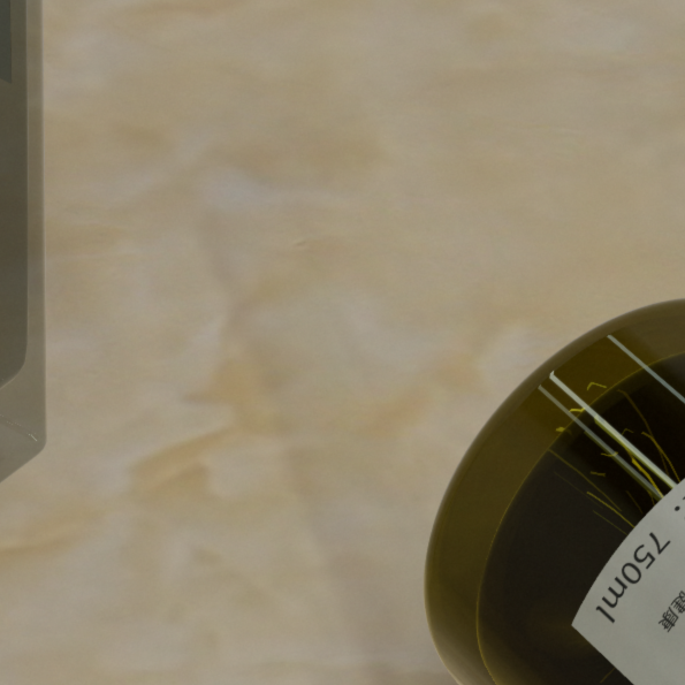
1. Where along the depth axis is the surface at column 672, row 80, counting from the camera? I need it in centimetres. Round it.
80 centimetres
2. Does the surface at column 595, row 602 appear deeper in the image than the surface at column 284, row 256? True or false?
false
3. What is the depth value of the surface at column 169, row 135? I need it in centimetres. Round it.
78 centimetres
